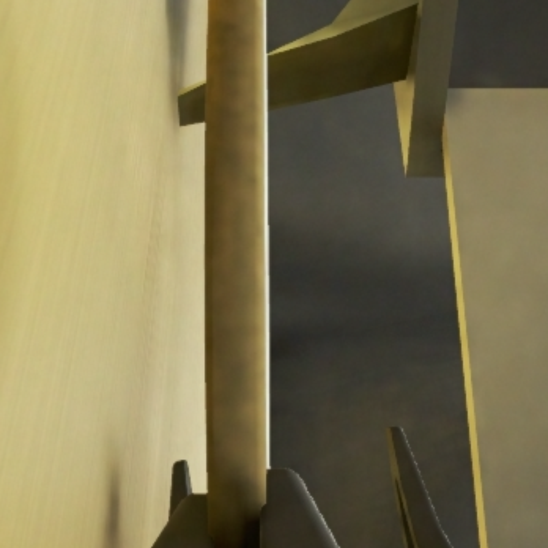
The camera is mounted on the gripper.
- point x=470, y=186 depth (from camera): 55.1 cm
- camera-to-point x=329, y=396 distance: 132.9 cm
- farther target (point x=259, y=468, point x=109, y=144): point x=109, y=144
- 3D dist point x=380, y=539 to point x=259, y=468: 99.5 cm
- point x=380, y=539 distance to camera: 106.6 cm
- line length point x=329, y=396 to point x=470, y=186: 79.8 cm
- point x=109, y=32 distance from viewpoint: 35.3 cm
